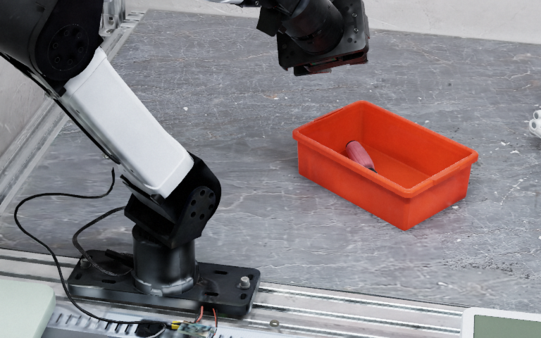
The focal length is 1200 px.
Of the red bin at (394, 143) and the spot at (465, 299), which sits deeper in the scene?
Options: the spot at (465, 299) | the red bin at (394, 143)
the red bin at (394, 143)

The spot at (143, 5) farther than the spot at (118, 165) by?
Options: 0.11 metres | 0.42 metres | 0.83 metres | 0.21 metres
0.83 metres

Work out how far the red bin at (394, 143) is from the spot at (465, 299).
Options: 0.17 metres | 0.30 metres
0.30 metres

